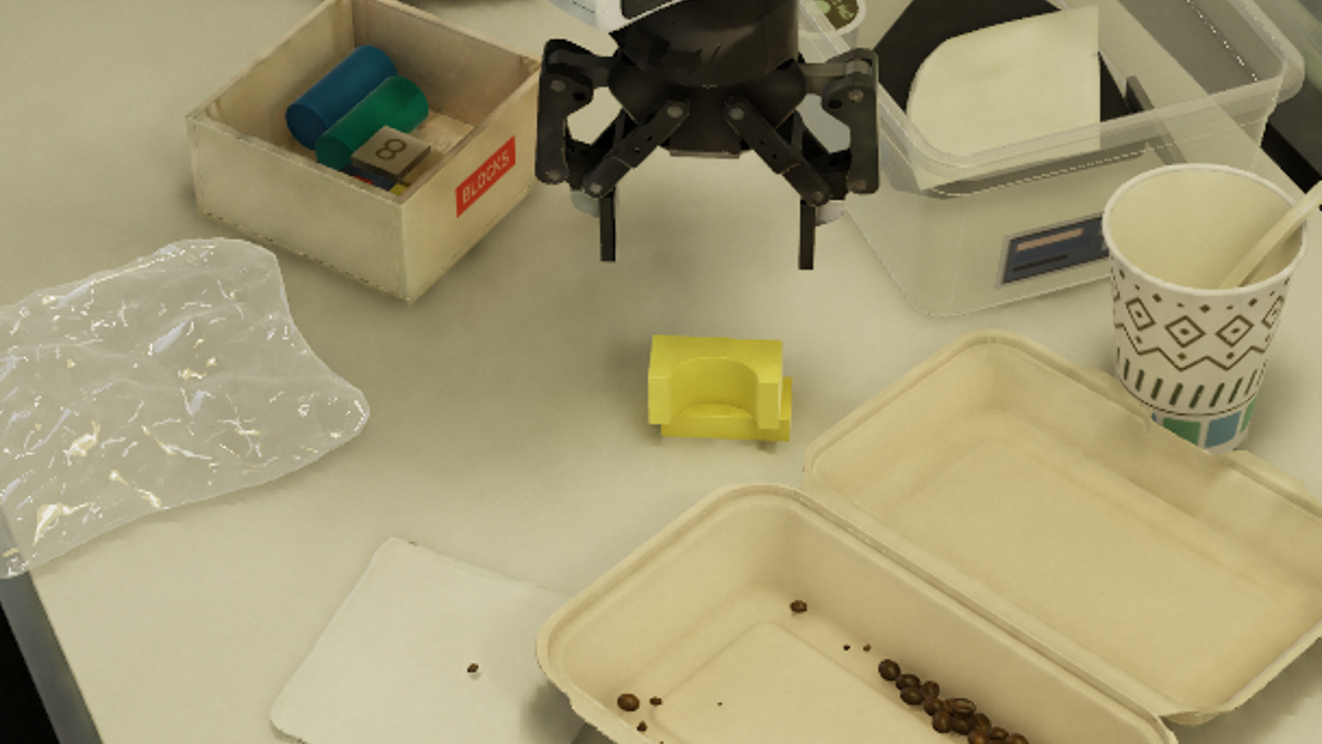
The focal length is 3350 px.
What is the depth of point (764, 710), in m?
1.411
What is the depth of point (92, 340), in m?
1.559
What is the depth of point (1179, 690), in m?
1.406
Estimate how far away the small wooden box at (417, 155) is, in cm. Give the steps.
Real size ≈ 15.5 cm
Endpoints: (234, 76), (519, 200)
Size in pixels = √((519 - 234)² + (200 - 76)²) = 311 px
Distance = focal length · real size / size in pixels = 3350 · 15.5 / 311 = 167.0 cm
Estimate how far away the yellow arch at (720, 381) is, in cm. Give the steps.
Real size ≈ 6.0 cm
Endpoints: (648, 378), (782, 384)
Size in pixels = √((782 - 648)² + (384 - 378)²) = 134 px
Distance = focal length · real size / size in pixels = 3350 · 6.0 / 134 = 150.0 cm
